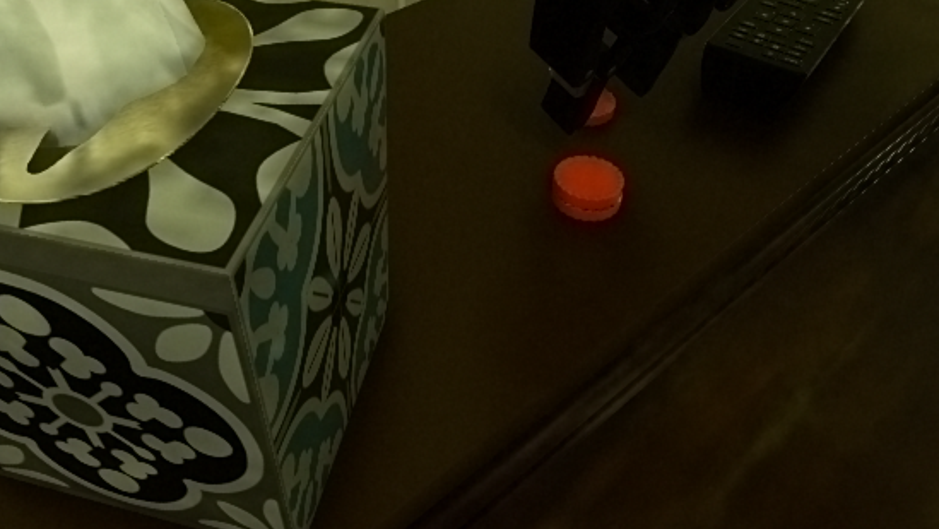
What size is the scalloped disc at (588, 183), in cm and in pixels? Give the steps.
Physical span ~ 3.2 cm
Edges: (552, 183), (623, 183)
Span in the image = 623 - 552 = 71 px
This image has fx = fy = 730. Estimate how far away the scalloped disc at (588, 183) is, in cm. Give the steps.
Depth = focal length * physical span / span in the image = 730 * 3.2 / 71 = 32.9 cm
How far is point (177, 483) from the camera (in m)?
0.21
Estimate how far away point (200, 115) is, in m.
0.17
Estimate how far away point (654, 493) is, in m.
0.28
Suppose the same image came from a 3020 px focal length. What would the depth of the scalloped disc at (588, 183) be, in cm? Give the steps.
Depth = focal length * physical span / span in the image = 3020 * 3.2 / 71 = 136.1 cm
